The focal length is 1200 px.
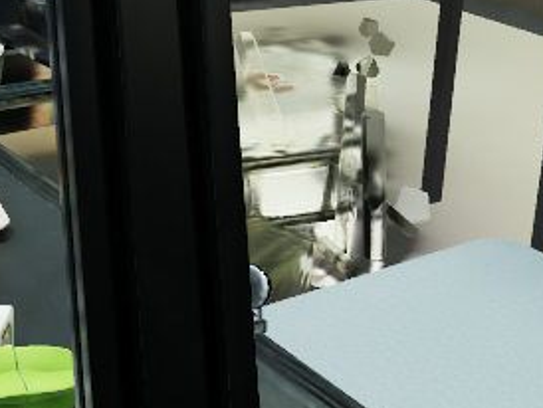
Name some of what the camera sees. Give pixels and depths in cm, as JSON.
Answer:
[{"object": "green toy", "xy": [52, 393], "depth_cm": 69.1}]

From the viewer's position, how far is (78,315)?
0.282m

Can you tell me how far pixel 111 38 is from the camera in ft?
0.899

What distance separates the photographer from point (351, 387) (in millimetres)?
1076

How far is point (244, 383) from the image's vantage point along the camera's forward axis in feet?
0.933

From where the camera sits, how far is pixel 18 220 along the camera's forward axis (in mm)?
963

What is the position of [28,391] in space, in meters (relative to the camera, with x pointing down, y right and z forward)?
(0.104, -0.135, 0.681)

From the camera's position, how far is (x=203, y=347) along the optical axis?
0.281 m

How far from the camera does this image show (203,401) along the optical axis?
281 mm

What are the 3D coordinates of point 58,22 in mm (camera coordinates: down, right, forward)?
(-41, -48, 268)

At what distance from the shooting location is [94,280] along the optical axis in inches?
10.64
